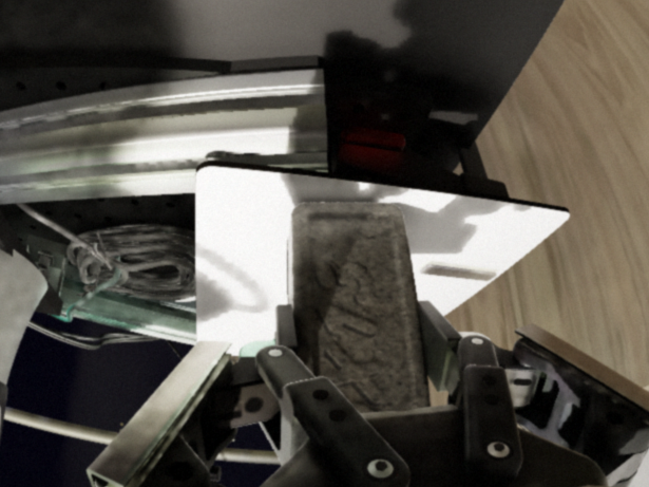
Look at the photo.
The approach depth from the fingertips to the grey cable coil at column 150, row 284 is about one hundred eighty-six millimetres.
The left-right offset of the grey cable coil at column 150, row 284 with respect to the end effector is one hundred forty-three millimetres left.
